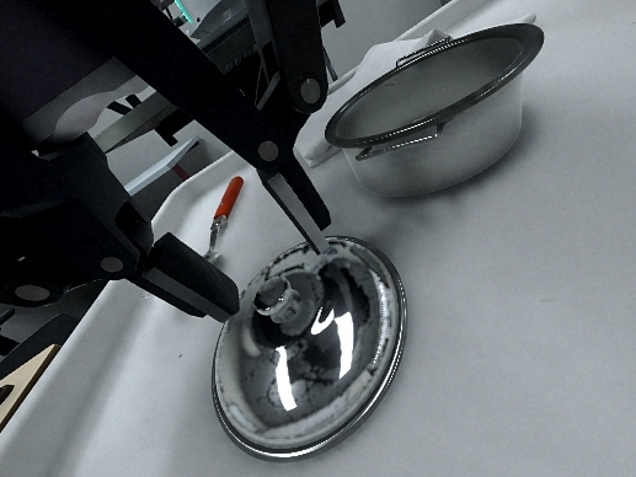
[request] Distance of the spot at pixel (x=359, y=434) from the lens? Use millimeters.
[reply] 67 millimetres.
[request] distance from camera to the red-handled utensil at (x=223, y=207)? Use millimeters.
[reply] 233 millimetres.
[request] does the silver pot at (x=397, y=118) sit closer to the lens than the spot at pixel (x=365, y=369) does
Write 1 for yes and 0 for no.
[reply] 0
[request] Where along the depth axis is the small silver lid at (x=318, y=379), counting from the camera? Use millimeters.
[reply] 74 millimetres.
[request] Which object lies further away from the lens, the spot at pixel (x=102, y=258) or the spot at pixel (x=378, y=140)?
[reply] The spot at pixel (x=378, y=140).
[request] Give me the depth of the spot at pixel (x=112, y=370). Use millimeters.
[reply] 150 millimetres.
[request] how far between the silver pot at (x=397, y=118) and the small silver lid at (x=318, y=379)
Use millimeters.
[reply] 172 millimetres.
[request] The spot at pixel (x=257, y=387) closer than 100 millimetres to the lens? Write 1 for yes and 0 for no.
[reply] 1
